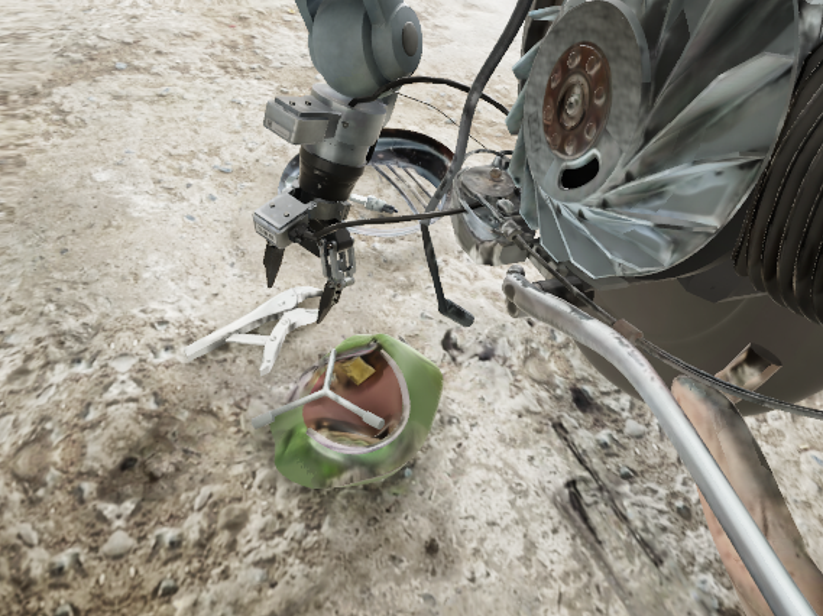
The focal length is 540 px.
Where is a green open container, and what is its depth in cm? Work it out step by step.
Position in the image: (401, 396)
Edge pixels: (301, 485), (419, 351)
Size in the image = √((419 − 301)² + (485 − 351)²) = 179 px
Actual size ≈ 18.9 cm
Distance from the camera = focal length × actual size ÷ size in the image = 540 × 18.9 ÷ 179 = 57.0 cm
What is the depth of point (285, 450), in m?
0.543
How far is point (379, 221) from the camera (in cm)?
47.0
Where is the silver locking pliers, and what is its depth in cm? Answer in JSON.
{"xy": [268, 310], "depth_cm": 65.4}
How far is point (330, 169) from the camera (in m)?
0.526
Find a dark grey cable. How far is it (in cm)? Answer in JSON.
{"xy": [522, 2], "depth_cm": 35.8}
